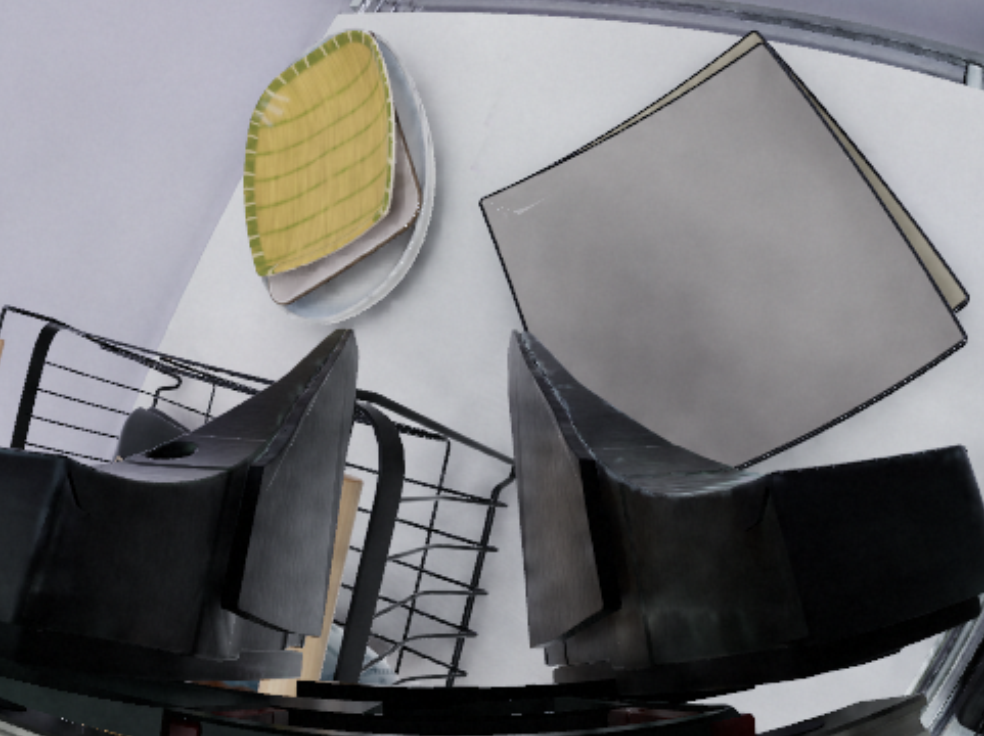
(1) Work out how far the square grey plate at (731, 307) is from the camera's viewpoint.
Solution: 0.295 meters from the camera.
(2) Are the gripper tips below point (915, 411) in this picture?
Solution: No.
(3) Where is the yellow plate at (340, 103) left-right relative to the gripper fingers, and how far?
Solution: It comes to 0.088 meters to the left.
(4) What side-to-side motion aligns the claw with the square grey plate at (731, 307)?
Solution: 0.157 meters to the right, more or less.
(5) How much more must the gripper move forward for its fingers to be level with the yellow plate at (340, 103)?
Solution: 0.373 meters along the approach axis.
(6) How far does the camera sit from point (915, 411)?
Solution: Close to 0.235 meters.
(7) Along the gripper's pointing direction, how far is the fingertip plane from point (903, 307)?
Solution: 0.057 meters ahead.
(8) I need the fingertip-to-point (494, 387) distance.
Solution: 0.251 meters from the fingertips.
